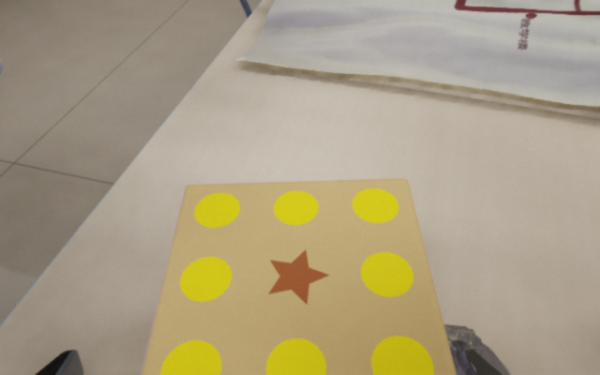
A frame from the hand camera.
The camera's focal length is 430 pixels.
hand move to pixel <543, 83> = 135 mm to the right, 31 mm up, 139 mm forward
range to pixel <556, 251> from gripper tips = 117 mm
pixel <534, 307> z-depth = 144 mm
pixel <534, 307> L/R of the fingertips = right
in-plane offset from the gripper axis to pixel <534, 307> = 87 mm to the right, 18 mm down
